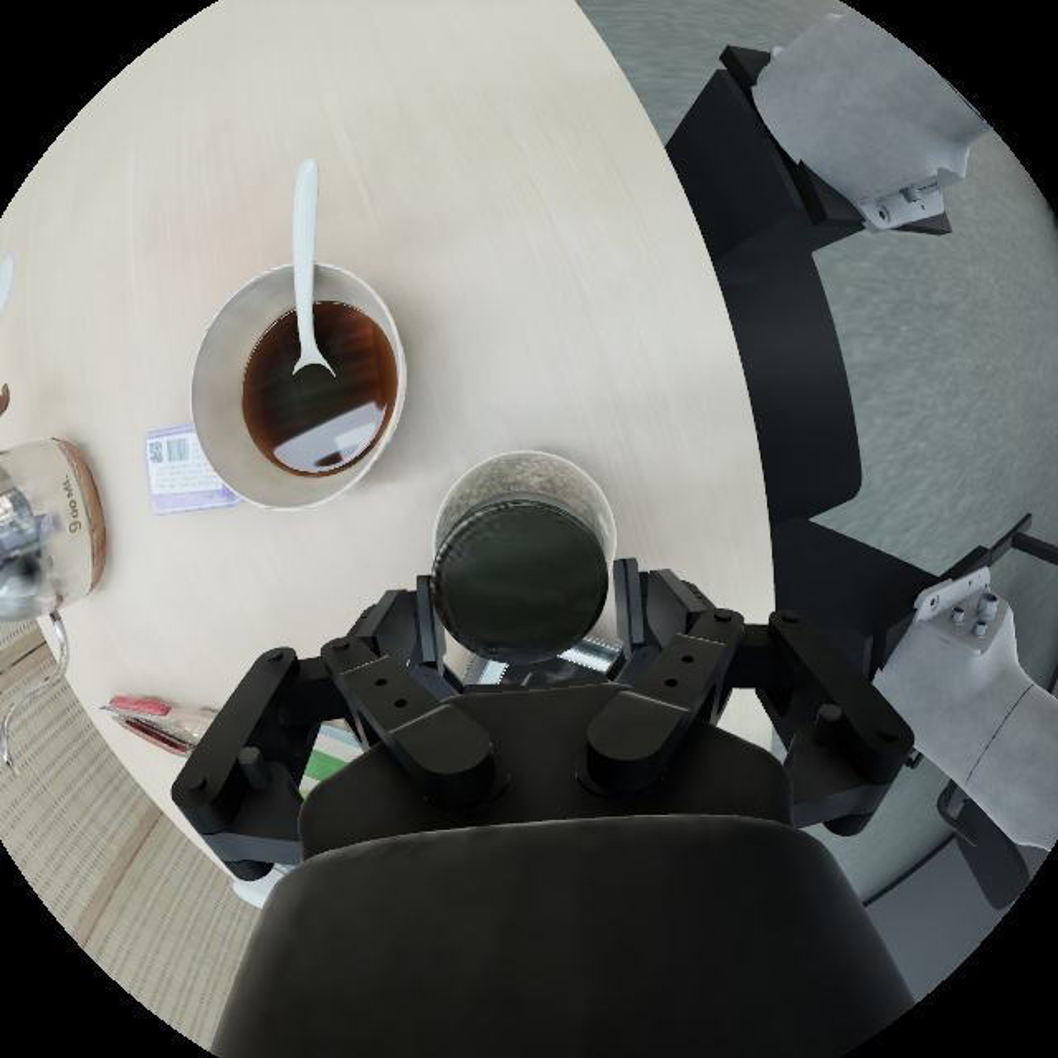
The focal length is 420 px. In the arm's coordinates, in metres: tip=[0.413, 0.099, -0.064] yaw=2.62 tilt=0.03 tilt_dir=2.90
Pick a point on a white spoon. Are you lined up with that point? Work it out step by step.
White spoon: at (305, 305)
Spot straight below the gripper: (529, 595)
Offset right in the image ~ -0.094 m
Offset up in the image ~ 0.131 m
Image right, in the arm's axes = (cos(yaw), sin(yaw)) = (cos(2.62), sin(2.62)) = (-0.867, 0.498)
Image up, in the arm's axes = (-sin(yaw), cos(yaw)) = (-0.498, -0.867)
Move = offset right * image right + offset up * image up = -0.094 * (-0.867, 0.498) + 0.131 * (-0.498, -0.867) = (0.016, -0.160) m
Target = tip + move = (0.413, 0.099) + (0.016, -0.160) = (0.429, -0.061) m
Length of the move = sqrt(0.016**2 + (-0.160)**2) = 0.161 m
Lined up (within 0.02 m)? 0.161 >= 0.02, so no
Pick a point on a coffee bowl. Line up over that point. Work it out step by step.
Coffee bowl: at (253, 437)
Spot straight below the gripper: (529, 595)
Offset right in the image ~ -0.147 m
Offset up in the image ~ 0.073 m
Image right, in the arm's axes = (cos(yaw), sin(yaw)) = (cos(2.62), sin(2.62)) = (-0.867, 0.498)
Image up, in the arm's axes = (-sin(yaw), cos(yaw)) = (-0.498, -0.867)
Move = offset right * image right + offset up * image up = -0.147 * (-0.867, 0.498) + 0.073 * (-0.498, -0.867) = (0.091, -0.136) m
Target = tip + move = (0.413, 0.099) + (0.091, -0.136) = (0.504, -0.037) m
Length of the move = sqrt(0.091**2 + (-0.136)**2) = 0.164 m
Lined up before moving (within 0.02 m)? 0.164 >= 0.02, so no
